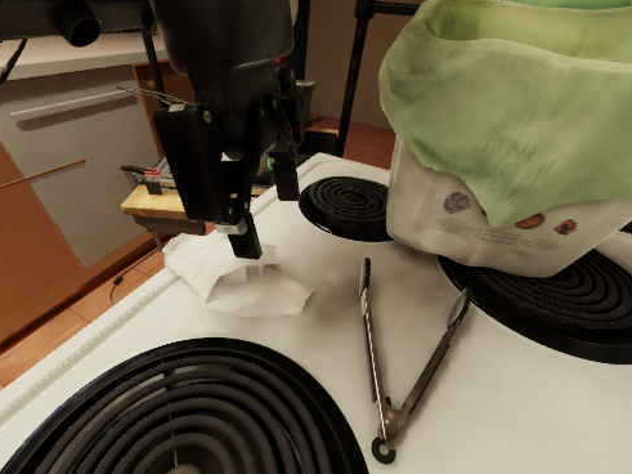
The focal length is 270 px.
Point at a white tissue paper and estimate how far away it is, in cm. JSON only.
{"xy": [252, 280], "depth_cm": 30.4}
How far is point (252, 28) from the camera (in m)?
0.132
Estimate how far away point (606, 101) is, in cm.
18.1
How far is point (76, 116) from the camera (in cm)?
109.5
